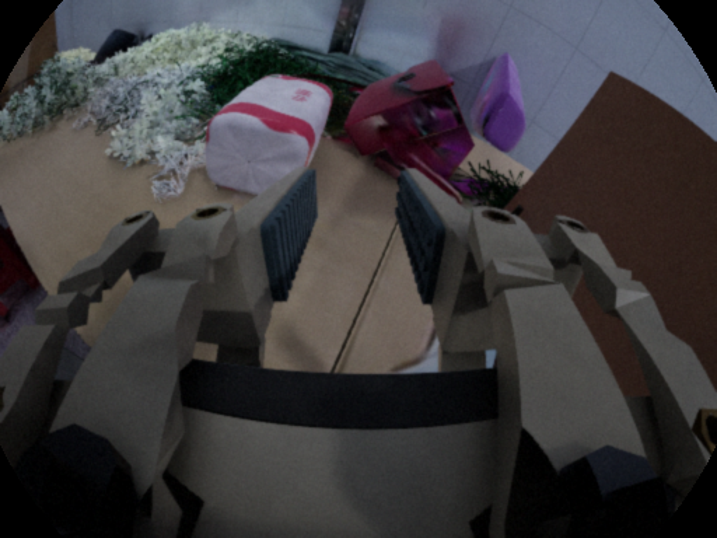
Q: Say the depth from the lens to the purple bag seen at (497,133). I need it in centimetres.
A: It's 29.5 centimetres away.
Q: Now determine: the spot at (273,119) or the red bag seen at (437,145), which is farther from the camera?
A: The more distant is the red bag seen at (437,145).
